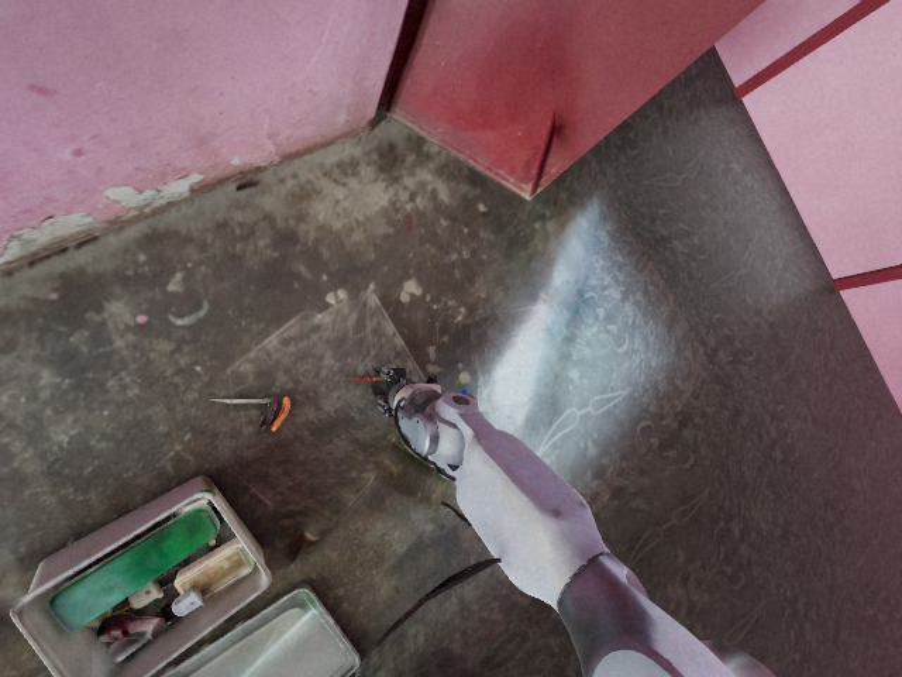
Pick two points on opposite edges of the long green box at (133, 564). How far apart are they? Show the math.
Real size ≈ 6.3 cm
Opposite edges: (123, 548), (146, 583)
Size in pixels = sqrt((146 - 123)^2 + (583 - 548)^2) = 42 px
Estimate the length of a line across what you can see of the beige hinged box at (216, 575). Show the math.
Real size ≈ 6.4 cm
Opposite edges: (203, 555), (224, 588)
Size in pixels = sqrt((224 - 203)^2 + (588 - 555)^2) = 39 px
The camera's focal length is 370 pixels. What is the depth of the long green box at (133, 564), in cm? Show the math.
Depth = focal length * real size / size in pixels = 370 * 6.3 / 42 = 55.5 cm
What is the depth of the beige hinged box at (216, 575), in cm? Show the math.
Depth = focal length * real size / size in pixels = 370 * 6.4 / 39 = 60.7 cm
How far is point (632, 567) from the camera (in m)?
0.997
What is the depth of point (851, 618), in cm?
136.4
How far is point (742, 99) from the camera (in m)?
1.587
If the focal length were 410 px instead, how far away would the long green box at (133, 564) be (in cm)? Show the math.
Depth = focal length * real size / size in pixels = 410 * 6.3 / 42 = 61.5 cm
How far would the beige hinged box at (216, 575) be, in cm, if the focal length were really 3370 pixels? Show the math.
Depth = focal length * real size / size in pixels = 3370 * 6.4 / 39 = 553.0 cm
